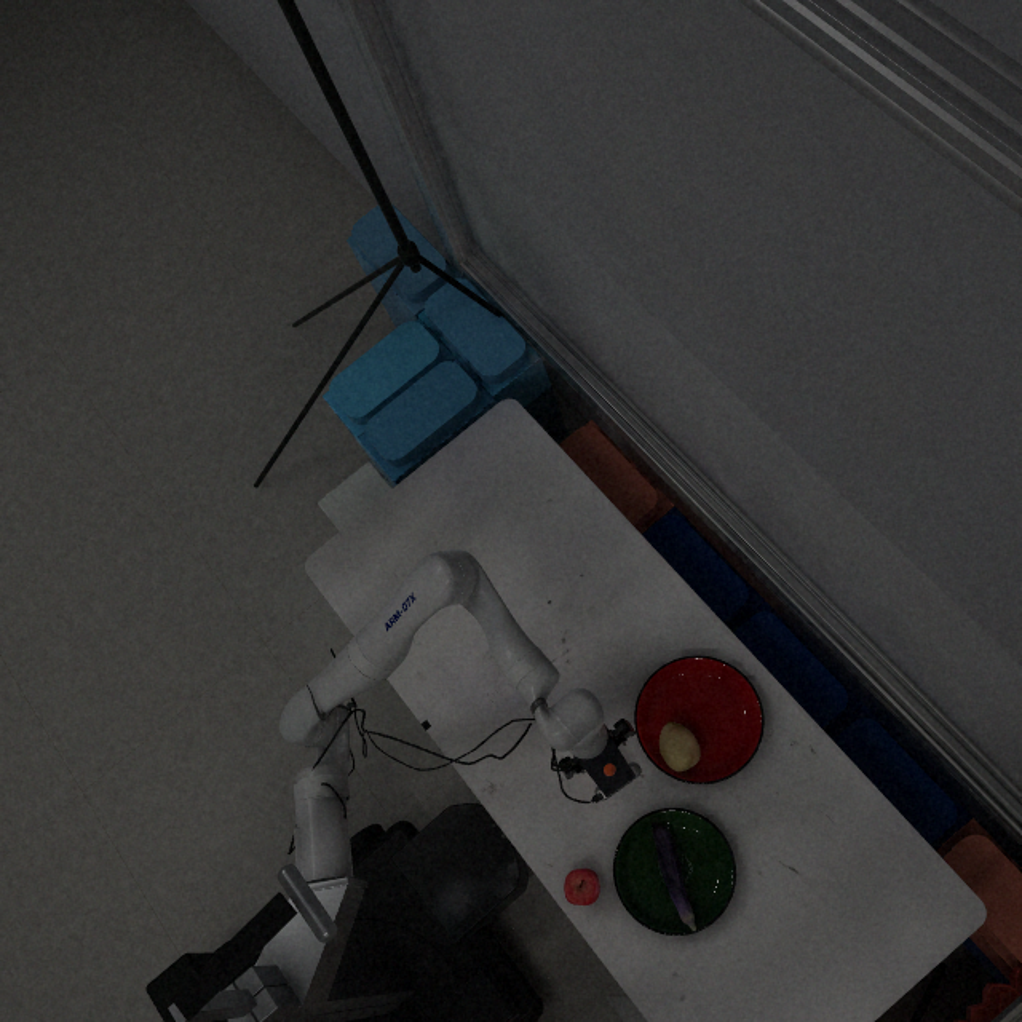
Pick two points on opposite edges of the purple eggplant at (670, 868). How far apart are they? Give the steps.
True size ~ 18.3 cm
Edge pixels: (659, 822), (685, 924)
Apparent size = sqrt((685 - 659)**2 + (924 - 822)**2) = 105 px
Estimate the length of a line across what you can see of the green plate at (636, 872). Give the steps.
True size ~ 22.5 cm
Edge pixels: (674, 808), (674, 935)
Apparent size = 935 - 808 = 127 px
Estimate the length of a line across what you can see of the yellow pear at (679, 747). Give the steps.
True size ~ 9.1 cm
Edge pixels: (667, 724), (689, 767)
Apparent size = sqrt((689 - 667)**2 + (767 - 724)**2) = 48 px
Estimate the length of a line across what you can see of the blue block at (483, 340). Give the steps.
True size ~ 34.4 cm
Edge pixels: (436, 290), (535, 397)
Apparent size = sqrt((535 - 436)**2 + (397 - 290)**2) = 146 px
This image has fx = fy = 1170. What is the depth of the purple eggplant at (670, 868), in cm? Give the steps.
Distance from the camera = focal length * true size / apparent size = 1170 * 18.3 / 105 = 203.9 cm
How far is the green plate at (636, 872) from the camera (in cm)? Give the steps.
Distance from the camera = focal length * true size / apparent size = 1170 * 22.5 / 127 = 207.3 cm
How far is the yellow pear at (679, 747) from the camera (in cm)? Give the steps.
Distance from the camera = focal length * true size / apparent size = 1170 * 9.1 / 48 = 221.8 cm
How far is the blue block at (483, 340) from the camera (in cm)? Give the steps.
Distance from the camera = focal length * true size / apparent size = 1170 * 34.4 / 146 = 275.7 cm
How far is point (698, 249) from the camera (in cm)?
164.8
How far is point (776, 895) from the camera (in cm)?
214.3
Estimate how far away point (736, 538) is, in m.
2.429
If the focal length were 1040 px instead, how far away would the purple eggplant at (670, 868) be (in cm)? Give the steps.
Distance from the camera = focal length * true size / apparent size = 1040 * 18.3 / 105 = 181.3 cm
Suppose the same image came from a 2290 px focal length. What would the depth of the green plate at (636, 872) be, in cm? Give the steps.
Distance from the camera = focal length * true size / apparent size = 2290 * 22.5 / 127 = 405.7 cm
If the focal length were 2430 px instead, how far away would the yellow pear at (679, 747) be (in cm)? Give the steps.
Distance from the camera = focal length * true size / apparent size = 2430 * 9.1 / 48 = 460.7 cm
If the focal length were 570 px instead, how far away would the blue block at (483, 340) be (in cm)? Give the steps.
Distance from the camera = focal length * true size / apparent size = 570 * 34.4 / 146 = 134.3 cm
